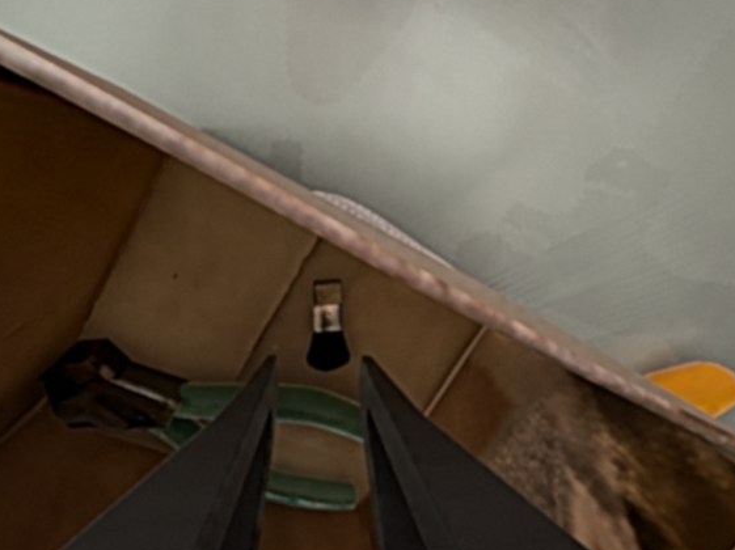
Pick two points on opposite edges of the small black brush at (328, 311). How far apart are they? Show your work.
Real size ~ 4.1 cm
Endpoints: (328, 278), (328, 371)
Size in pixels = 371 - 278 = 93 px
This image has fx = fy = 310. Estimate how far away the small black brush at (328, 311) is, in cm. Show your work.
Depth = focal length * real size / size in pixels = 310 * 4.1 / 93 = 13.7 cm
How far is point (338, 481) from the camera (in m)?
0.148
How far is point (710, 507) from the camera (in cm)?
6.6
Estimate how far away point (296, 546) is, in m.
0.128
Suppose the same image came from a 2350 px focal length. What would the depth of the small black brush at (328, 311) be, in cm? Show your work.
Depth = focal length * real size / size in pixels = 2350 * 4.1 / 93 = 103.6 cm
